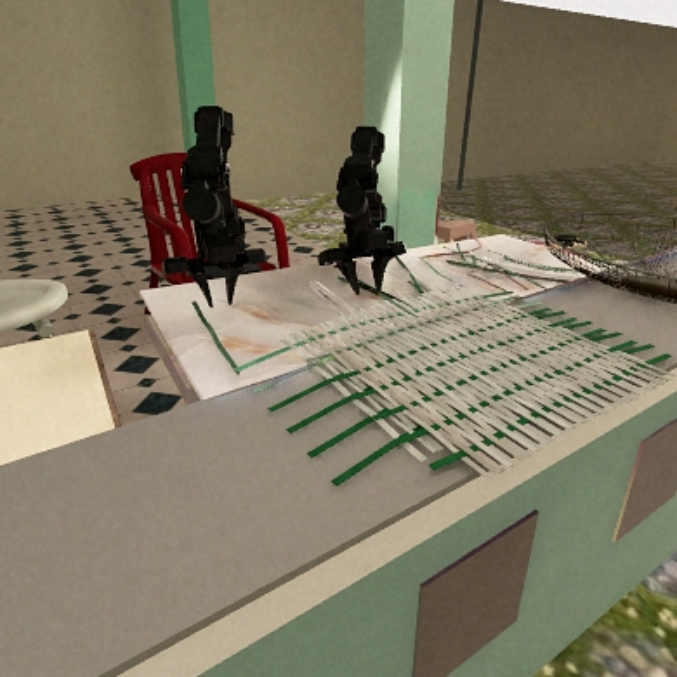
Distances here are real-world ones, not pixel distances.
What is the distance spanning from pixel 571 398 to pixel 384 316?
0.30 metres

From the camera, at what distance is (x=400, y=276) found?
4.201 feet

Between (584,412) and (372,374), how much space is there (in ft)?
0.79

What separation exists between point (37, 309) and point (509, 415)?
1399mm

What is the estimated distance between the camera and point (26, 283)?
1.61m

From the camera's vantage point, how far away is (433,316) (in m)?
0.78

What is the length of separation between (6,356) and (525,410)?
37.96 inches

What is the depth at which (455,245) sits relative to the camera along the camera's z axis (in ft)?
5.13

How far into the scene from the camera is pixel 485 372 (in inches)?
24.49

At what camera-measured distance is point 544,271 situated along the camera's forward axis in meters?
1.32

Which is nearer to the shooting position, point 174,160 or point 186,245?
point 186,245

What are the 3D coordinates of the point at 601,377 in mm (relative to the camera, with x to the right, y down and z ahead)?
(319, 47, 607)

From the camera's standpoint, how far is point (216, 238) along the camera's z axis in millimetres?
873

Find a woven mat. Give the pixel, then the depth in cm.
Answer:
[440, 342], 69.0 cm

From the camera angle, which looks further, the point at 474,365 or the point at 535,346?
the point at 535,346

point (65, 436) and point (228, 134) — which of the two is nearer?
point (65, 436)

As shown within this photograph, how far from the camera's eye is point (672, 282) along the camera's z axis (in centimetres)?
88.3

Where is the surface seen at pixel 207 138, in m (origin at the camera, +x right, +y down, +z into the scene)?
(-0.249, -0.382, 0.916)
